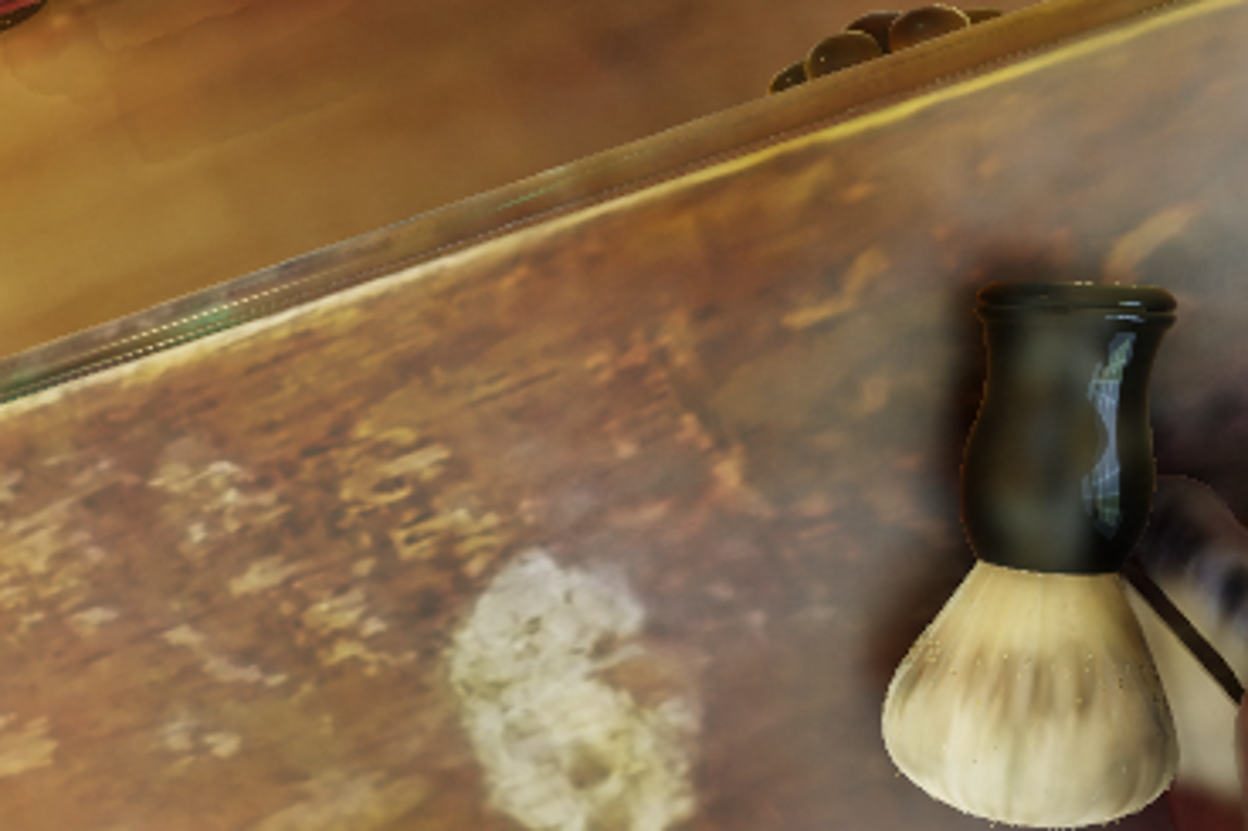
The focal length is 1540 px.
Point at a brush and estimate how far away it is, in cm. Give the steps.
Pixel: (1039, 737)
Edge pixels: (1030, 281), (1030, 823)
Apparent size = 823 - 281 = 542 px
True size ≈ 10.0 cm
Distance = focal length · true size / apparent size = 1540 · 10.0 / 542 = 28.4 cm
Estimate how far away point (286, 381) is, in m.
0.337
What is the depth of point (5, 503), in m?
0.353
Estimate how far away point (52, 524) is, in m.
0.353
